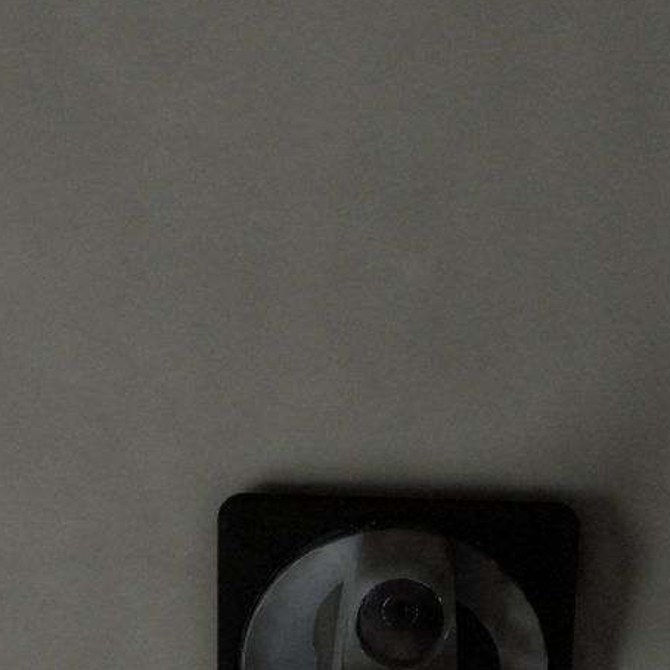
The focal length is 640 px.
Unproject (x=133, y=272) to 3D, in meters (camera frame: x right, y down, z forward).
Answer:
(-0.047, -0.015, 0.155)

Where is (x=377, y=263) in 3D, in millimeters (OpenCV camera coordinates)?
(10, -17, 151)

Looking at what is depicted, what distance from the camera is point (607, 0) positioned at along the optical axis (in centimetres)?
14.4

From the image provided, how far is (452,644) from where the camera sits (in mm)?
143

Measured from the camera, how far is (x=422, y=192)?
0.490ft

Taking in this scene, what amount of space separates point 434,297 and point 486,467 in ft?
0.141

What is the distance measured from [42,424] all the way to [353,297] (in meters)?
0.082

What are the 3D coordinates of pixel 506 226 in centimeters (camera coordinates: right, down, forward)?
(4.0, -2.5, 14.9)

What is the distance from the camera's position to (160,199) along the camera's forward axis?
15.3cm

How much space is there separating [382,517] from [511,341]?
0.052m

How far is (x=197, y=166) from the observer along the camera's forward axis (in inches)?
5.97

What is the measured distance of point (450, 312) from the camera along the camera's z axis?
15.1 centimetres

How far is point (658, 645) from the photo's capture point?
0.156m

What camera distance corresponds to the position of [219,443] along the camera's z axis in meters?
0.157

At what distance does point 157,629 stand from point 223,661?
0.019 metres

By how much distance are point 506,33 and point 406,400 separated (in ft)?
0.287

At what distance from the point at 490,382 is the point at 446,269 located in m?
0.029

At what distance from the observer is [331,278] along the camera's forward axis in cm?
15.2
